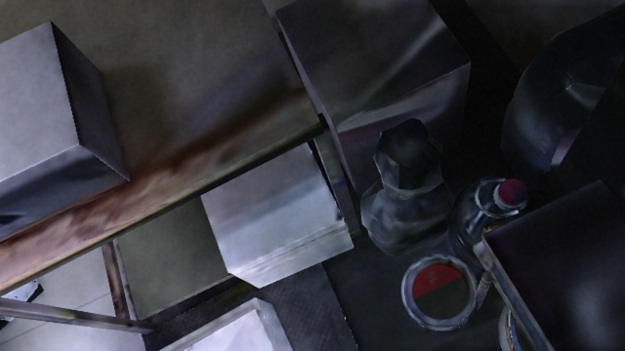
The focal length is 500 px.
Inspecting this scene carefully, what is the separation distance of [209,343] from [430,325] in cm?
59.6

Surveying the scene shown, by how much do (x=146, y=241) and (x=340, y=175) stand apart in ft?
2.499

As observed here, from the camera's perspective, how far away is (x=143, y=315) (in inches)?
60.18

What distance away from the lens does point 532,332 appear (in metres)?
0.970

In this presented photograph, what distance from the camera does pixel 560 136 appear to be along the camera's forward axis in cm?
123.0

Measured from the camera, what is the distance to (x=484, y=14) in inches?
77.21

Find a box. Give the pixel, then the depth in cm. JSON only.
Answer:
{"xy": [274, 266], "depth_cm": 133.6}

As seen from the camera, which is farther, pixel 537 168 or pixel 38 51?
pixel 537 168

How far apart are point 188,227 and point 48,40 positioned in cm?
79.9

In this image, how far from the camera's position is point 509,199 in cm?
115.9

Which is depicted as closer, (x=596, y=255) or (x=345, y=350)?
(x=596, y=255)

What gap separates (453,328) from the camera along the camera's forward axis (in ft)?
4.400

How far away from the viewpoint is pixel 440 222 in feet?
4.580

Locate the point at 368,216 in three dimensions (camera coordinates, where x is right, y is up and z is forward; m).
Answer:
(0.149, -0.110, 1.340)

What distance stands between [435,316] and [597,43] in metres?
0.786

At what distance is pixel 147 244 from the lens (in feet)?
5.308

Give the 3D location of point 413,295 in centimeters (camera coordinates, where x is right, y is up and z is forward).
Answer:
(28.1, -33.6, 140.3)

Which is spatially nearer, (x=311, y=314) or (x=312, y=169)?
(x=312, y=169)
